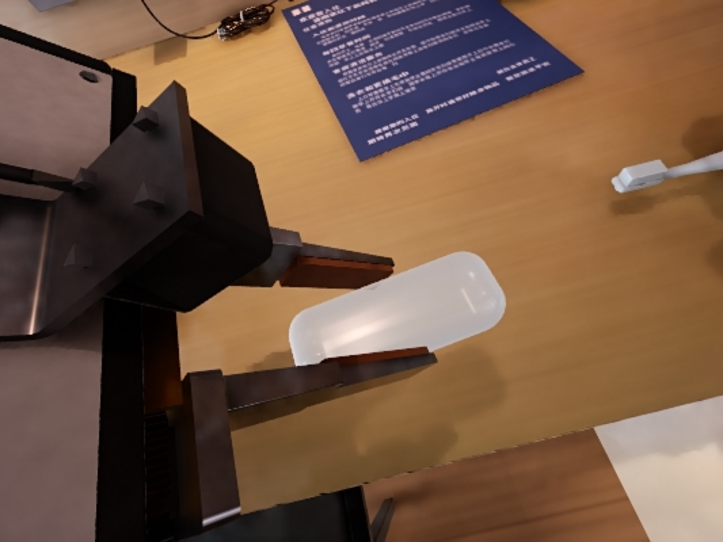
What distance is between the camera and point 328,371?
89 millimetres

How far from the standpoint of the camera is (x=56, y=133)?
72 mm

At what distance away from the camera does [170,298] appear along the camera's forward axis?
5.7cm

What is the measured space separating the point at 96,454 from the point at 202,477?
1.6 cm

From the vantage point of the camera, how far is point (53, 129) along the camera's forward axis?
0.237 ft

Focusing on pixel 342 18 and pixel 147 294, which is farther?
pixel 342 18

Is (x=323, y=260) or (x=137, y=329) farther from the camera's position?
(x=323, y=260)

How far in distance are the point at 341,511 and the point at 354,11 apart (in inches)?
25.10

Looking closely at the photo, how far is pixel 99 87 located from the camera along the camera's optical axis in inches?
3.41

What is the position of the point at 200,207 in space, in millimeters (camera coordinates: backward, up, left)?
(-41, 8, 20)

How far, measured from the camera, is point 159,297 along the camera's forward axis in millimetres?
56

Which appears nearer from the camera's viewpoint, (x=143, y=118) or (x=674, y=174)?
(x=143, y=118)

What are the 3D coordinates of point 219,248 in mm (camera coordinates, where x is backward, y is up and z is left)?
(-49, 3, 21)

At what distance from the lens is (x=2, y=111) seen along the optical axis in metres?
0.068

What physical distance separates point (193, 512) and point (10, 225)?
5.7cm

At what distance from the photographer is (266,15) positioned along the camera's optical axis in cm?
39.8
